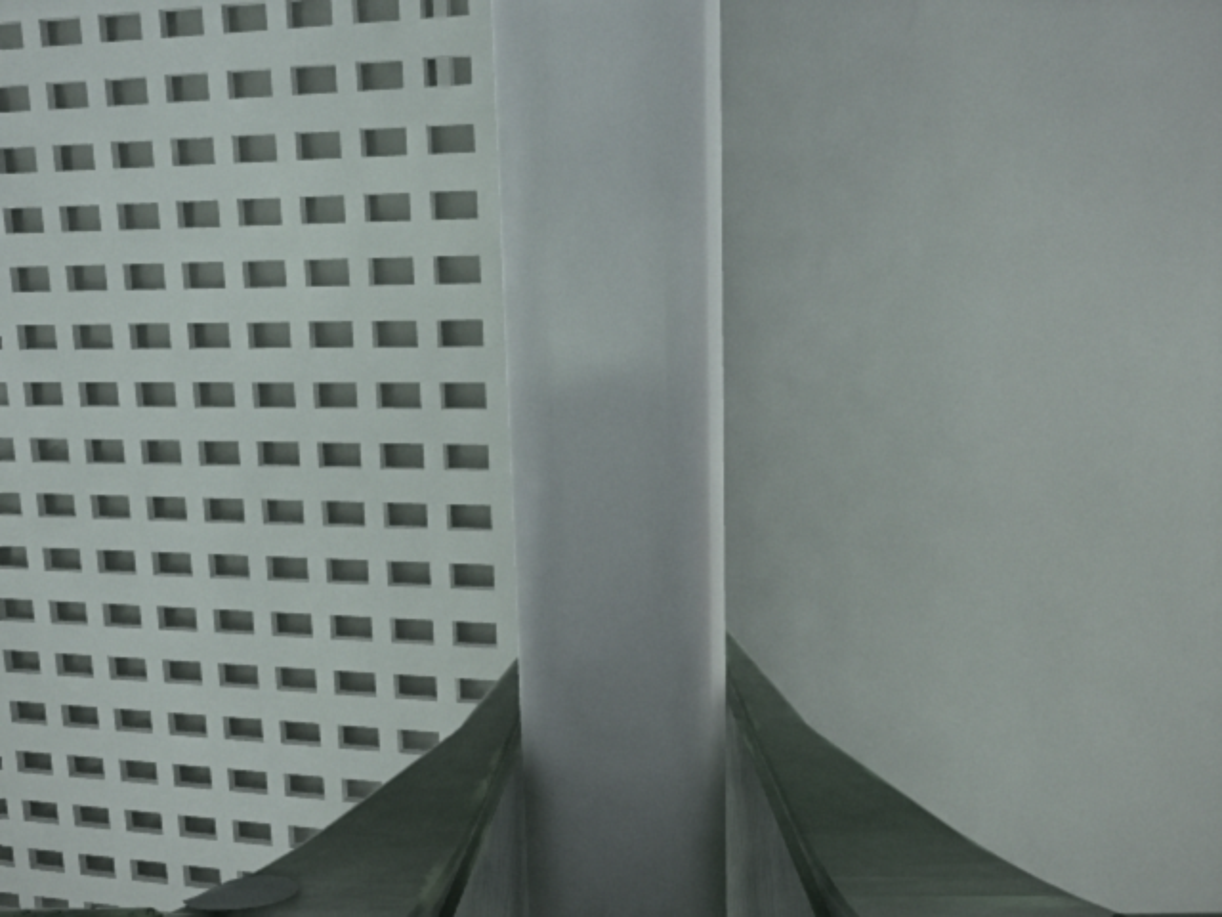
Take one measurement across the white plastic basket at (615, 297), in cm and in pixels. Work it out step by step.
True span ≈ 14.2 cm
Edge pixels: (363, 23), (363, 779)
Span in the image = 779 - 23 = 756 px
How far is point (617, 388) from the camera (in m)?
0.09
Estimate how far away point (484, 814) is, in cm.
8.8
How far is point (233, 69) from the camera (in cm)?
20.7
